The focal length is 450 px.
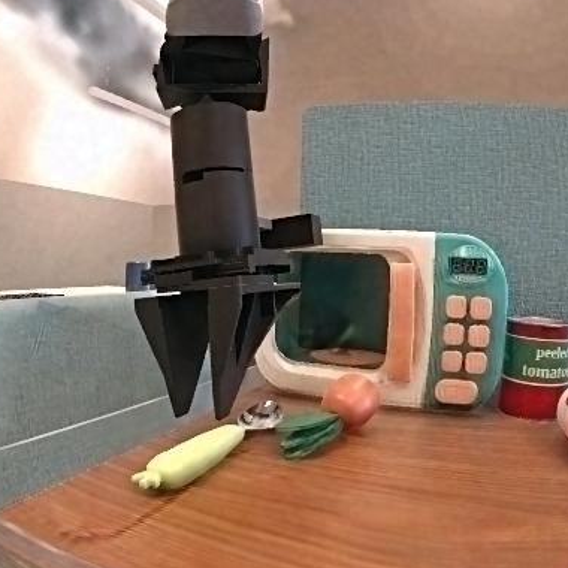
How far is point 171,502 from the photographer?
19.8cm

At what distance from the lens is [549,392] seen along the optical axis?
32.5 cm

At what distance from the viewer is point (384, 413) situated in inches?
14.11

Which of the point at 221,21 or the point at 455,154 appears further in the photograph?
the point at 455,154

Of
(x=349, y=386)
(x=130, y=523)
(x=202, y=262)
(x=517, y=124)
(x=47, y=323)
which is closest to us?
(x=130, y=523)

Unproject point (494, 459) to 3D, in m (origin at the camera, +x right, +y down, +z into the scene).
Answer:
(0.138, 0.112, 0.256)

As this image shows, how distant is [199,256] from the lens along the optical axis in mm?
276

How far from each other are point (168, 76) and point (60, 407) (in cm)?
28.2

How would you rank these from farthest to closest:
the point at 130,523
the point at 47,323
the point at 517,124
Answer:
1. the point at 517,124
2. the point at 47,323
3. the point at 130,523

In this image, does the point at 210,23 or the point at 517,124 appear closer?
the point at 210,23

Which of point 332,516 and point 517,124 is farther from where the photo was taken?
point 517,124

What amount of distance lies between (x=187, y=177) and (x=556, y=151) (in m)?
0.38

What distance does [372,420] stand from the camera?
0.34 m

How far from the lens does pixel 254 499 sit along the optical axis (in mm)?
208

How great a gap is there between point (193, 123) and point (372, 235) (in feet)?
0.58

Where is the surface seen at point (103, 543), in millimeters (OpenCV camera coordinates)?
(-75, 108, 155)

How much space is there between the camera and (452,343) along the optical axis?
0.35m

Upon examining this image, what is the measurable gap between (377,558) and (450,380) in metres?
0.22

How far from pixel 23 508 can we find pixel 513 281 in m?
0.46

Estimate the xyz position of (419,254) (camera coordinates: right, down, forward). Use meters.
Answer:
(0.112, -0.025, 0.362)

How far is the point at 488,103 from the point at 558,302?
0.23 metres

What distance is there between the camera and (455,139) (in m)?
0.45

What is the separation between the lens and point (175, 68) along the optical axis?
303 mm
